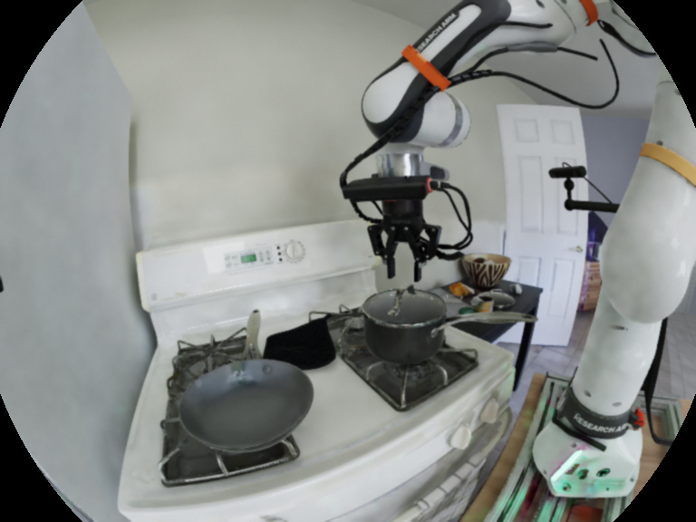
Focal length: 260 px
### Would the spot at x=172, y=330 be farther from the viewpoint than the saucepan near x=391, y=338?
yes

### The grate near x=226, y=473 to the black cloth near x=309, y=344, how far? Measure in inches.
15.1

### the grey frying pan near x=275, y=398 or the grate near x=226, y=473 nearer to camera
grate

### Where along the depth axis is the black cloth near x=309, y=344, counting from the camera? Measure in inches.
23.7

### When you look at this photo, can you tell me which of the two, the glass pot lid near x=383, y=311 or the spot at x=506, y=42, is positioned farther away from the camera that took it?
glass pot lid near x=383, y=311

